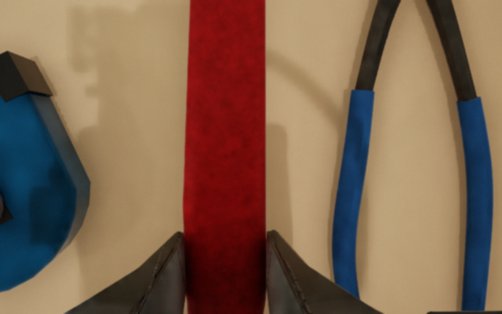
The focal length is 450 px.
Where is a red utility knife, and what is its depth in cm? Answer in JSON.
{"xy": [215, 82], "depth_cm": 12.9}
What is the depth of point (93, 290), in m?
0.171
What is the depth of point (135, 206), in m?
0.170
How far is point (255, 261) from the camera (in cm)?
13.7
